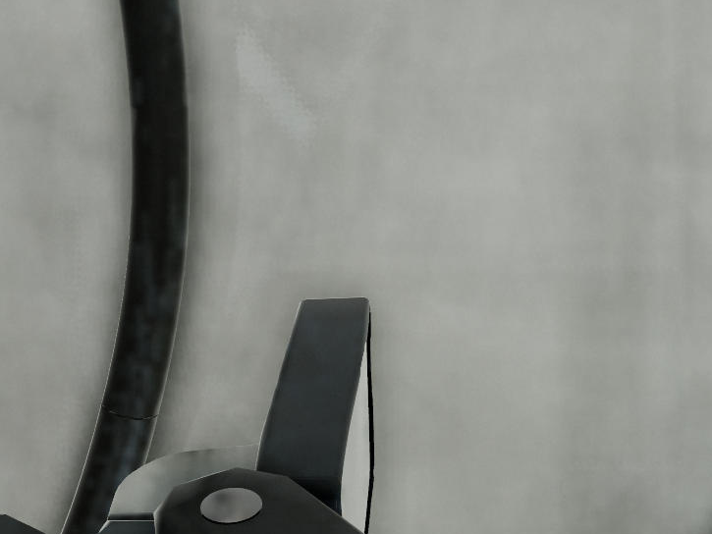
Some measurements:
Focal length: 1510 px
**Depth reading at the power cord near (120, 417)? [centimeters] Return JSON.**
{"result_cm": 17.4}

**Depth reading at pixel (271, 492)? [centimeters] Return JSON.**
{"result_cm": 11.5}

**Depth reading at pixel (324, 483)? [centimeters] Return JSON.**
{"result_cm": 12.0}

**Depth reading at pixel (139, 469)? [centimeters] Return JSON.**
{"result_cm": 12.9}

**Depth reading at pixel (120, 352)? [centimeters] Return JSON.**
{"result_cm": 17.3}

